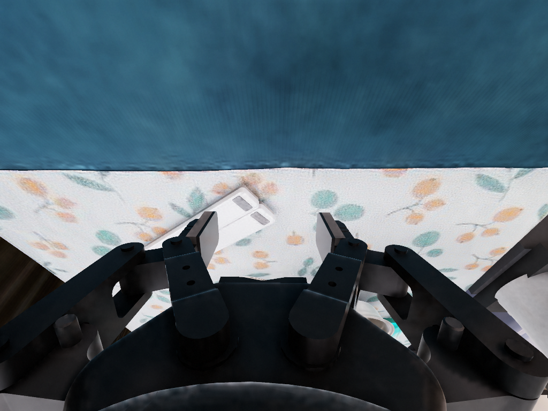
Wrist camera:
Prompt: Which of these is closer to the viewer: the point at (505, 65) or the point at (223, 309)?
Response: The point at (223, 309)

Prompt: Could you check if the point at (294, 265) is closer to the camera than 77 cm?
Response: Yes

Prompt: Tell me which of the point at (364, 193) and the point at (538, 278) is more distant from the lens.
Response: The point at (538, 278)

